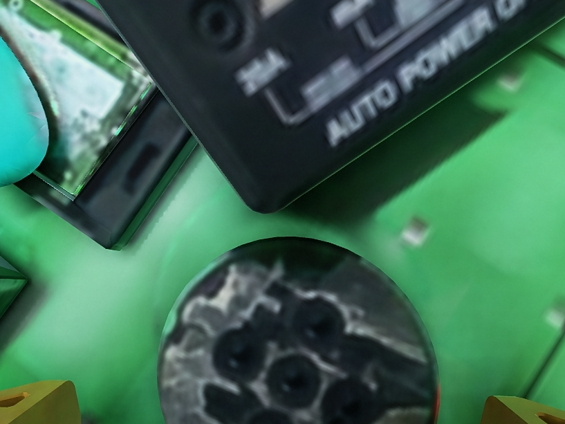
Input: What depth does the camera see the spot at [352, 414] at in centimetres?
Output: 10.9 centimetres
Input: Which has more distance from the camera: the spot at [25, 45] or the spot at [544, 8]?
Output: The spot at [25, 45]
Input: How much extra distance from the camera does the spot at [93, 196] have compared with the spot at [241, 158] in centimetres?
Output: 2.5 centimetres
